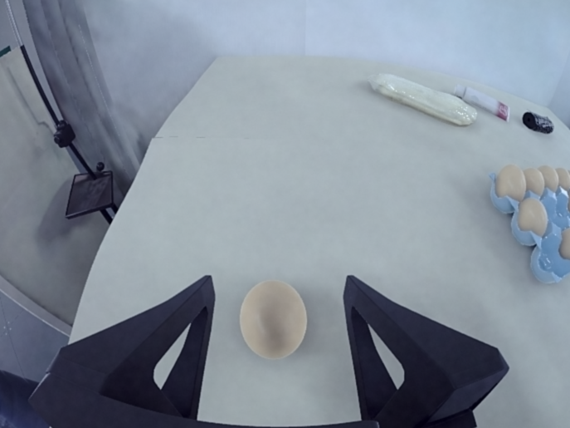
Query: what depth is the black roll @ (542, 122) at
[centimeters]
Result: Approx. 37.3 centimeters
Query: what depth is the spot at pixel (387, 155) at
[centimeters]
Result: Approx. 28.8 centimeters
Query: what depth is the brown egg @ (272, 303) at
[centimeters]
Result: Approx. 13.5 centimeters
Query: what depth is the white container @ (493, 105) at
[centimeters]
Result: Approx. 39.9 centimeters
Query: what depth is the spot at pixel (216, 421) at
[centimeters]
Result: Approx. 12.0 centimeters
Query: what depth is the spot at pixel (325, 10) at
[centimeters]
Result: Approx. 47.7 centimeters
